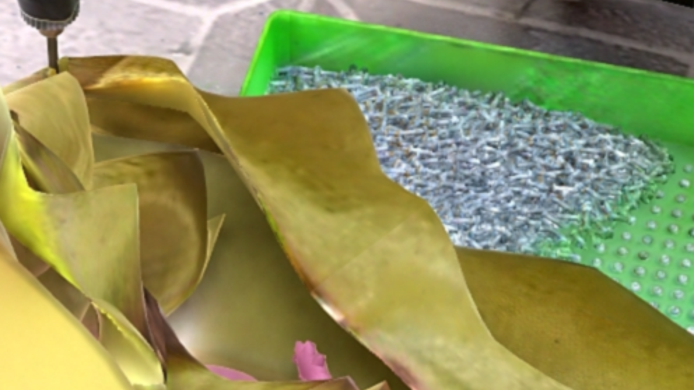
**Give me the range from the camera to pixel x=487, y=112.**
1.31 m.

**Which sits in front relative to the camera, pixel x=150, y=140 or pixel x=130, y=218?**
Pixel x=130, y=218.

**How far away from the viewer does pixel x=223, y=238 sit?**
1.22 m.

